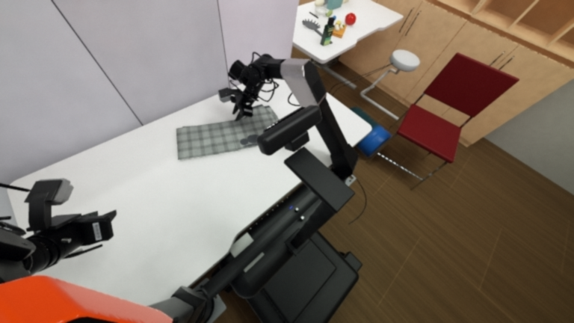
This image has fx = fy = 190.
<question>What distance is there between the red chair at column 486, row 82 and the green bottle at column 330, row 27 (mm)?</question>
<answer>1057 millimeters</answer>
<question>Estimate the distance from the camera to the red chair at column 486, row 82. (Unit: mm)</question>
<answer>1243 millimeters</answer>
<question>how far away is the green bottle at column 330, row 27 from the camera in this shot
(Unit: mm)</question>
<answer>1191 millimeters</answer>
